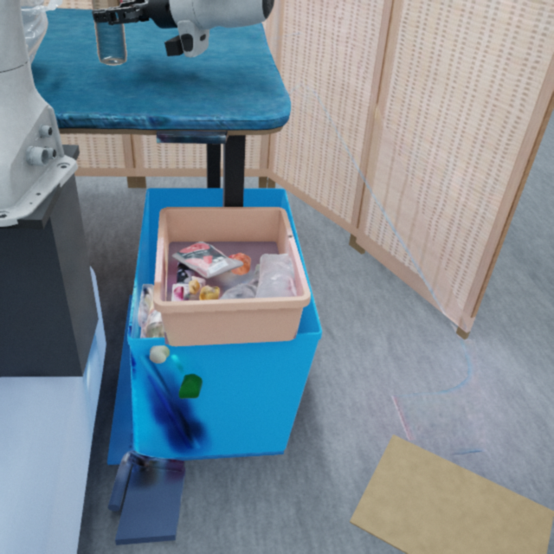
Between the peach storage crate seen at <275, 321> and point <271, 501>, the one more in the foreground is the peach storage crate seen at <275, 321>.
The depth of point <222, 101> is 1018 mm.
In camera coordinates, point <419, 421> has a depth of 1358 mm.
Along the camera's viewing axis, point <170, 215> is 1178 mm out.
The distance from the camera to point <418, 505> comes out to 1179 mm.
Going straight from the peach storage crate seen at <275, 321> to point <170, 215> covers 348 mm.
Between point <537, 262> and point <550, 431>, the greater distance from the camera belongs to point <537, 262>.
